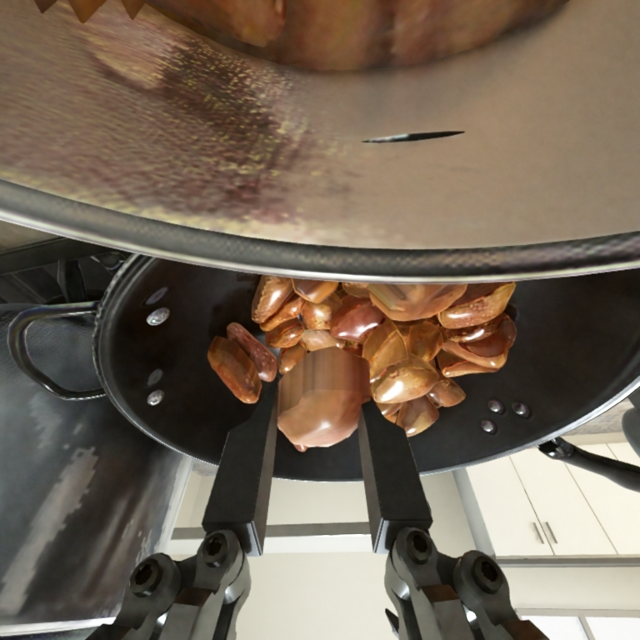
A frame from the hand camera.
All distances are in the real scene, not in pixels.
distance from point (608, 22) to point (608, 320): 14.8 cm.
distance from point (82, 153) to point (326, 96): 7.5 cm.
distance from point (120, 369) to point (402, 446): 15.5 cm.
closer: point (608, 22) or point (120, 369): Point (608, 22).
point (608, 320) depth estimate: 16.0 cm.
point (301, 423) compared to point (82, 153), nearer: Point (82, 153).
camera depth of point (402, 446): 8.2 cm.
